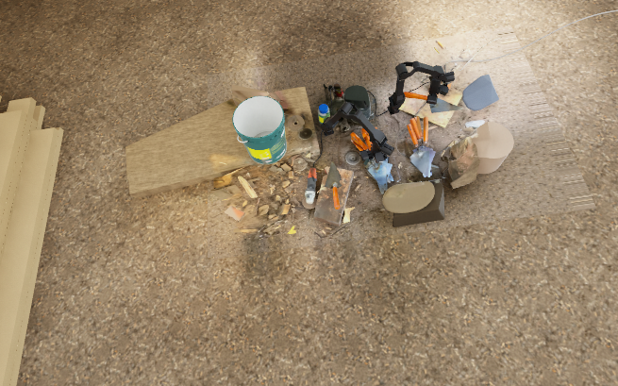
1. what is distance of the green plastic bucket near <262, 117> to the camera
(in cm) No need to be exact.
246 centimeters
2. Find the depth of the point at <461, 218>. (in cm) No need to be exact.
232 centimeters
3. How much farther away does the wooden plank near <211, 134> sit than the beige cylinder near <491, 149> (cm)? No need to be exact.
38 centimeters
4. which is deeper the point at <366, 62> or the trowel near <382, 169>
the point at <366, 62>
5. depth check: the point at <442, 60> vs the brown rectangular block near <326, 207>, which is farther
the point at <442, 60>
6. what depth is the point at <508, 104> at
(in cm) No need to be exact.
261 centimeters
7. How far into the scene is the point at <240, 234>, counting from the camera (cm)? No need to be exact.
242 centimeters
